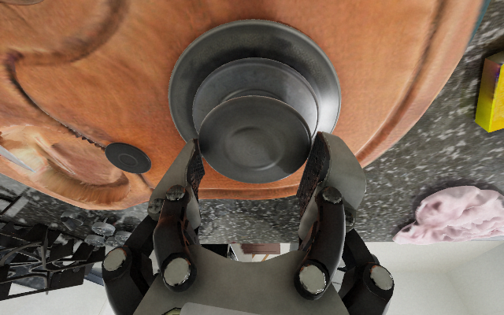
Input: side-to-side offset of the grey upturned stove knob at [102, 226] from fingertips
A) left by 12.2 inches
B) right by 12.2 inches
Output: A) left by 12.2 inches
Input: Measure how far the pink cloth at [472, 213] is from the gripper's fingertips.
A) 15.3 inches
B) 23.6 inches
C) 9.9 inches
Output: A) 15.3 inches
